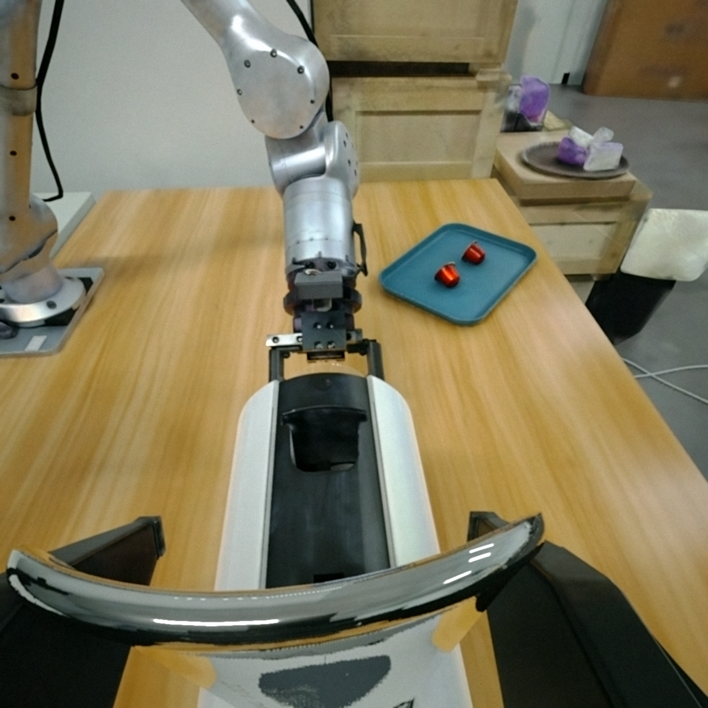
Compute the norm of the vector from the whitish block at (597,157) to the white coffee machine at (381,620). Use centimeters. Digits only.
141.9
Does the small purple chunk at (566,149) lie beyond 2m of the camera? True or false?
false
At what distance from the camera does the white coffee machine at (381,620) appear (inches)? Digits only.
1.1
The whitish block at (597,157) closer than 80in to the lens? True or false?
true
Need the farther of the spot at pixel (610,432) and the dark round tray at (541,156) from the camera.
dark round tray at (541,156)
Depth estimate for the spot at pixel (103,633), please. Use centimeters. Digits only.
2.7
